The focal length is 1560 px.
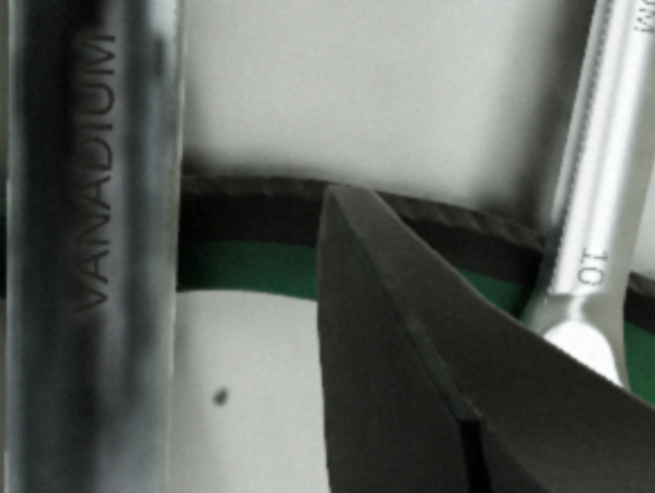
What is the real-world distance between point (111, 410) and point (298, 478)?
0.132 ft

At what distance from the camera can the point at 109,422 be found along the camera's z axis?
17.7 cm

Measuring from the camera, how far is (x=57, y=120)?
0.543 ft

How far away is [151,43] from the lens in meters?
0.16

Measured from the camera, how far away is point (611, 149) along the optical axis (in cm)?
17.8

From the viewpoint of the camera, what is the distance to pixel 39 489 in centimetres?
17.9

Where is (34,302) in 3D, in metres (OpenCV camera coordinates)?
(-0.033, 0.006, 0.172)

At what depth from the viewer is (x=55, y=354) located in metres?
0.17

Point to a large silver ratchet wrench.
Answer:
[66, 343]

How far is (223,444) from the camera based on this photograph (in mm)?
206

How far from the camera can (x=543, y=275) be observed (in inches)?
7.14

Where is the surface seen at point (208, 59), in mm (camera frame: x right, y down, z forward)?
(-14, -23, 188)
